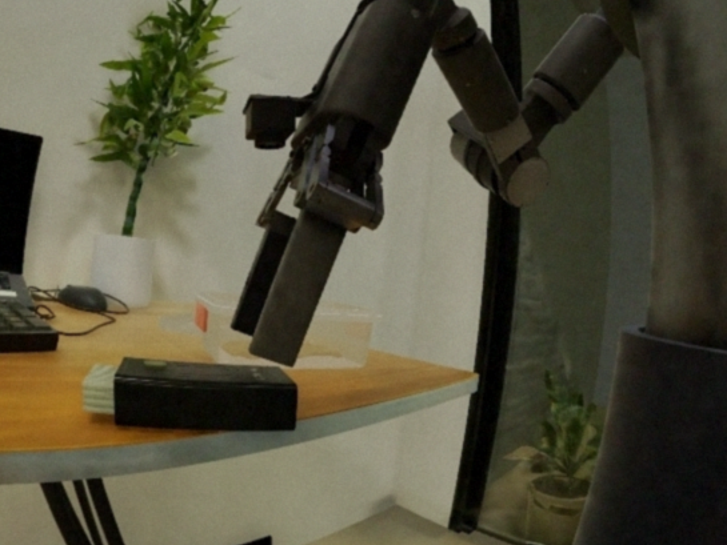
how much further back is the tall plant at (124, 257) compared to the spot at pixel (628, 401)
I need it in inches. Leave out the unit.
17.9
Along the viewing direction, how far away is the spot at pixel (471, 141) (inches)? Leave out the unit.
21.1
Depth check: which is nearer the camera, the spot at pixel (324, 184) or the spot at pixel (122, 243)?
spot at pixel (324, 184)
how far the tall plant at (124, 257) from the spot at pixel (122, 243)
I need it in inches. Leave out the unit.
0.9
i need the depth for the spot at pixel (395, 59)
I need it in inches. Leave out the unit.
7.7
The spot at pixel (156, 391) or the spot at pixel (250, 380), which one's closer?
spot at pixel (156, 391)
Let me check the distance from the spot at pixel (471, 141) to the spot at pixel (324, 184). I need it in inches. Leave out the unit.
17.0
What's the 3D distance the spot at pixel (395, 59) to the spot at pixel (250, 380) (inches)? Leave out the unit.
7.0
